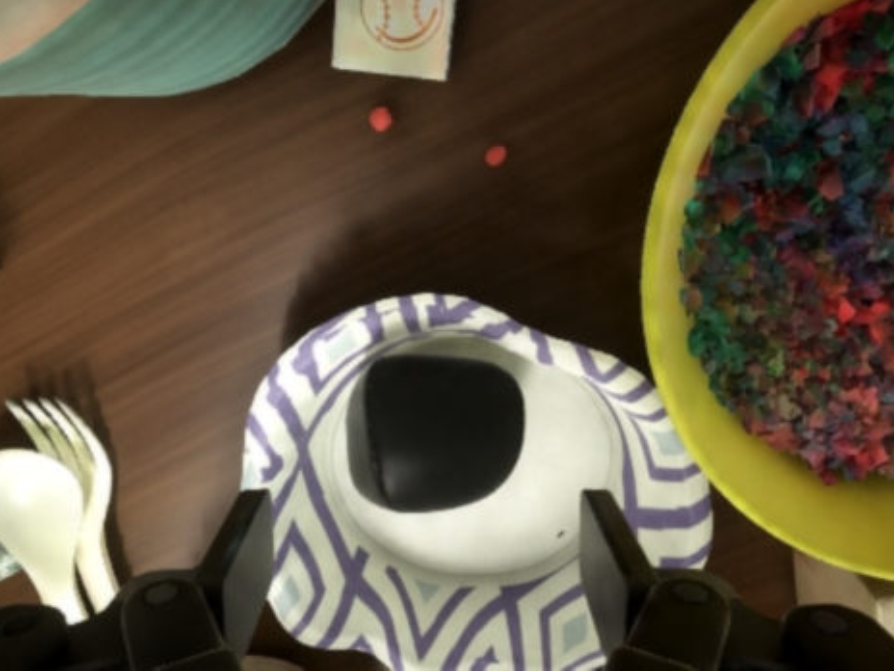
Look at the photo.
> Lateral offset direction of the spoon relative to the TCP: left or right?
left
> Still short of the spoon after the jaws advance 0.04 m straight ahead?
yes
> How far ahead along the tool axis is pixel 282,349 from the TCP? Measure in m.
0.092 m
> Determine whether the plastic utensil @ 93,554 is positioned to the right of the gripper in the frame.
no
> Gripper needs to go left or right to reach pixel 282,349?
left
> Quick one: in the hand's frame, is the spoon up or down from the tool line, and how far? Measure in m.
down by 0.055 m
> How far are the fingers' ends from pixel 686,342? Measure in m.
0.086 m
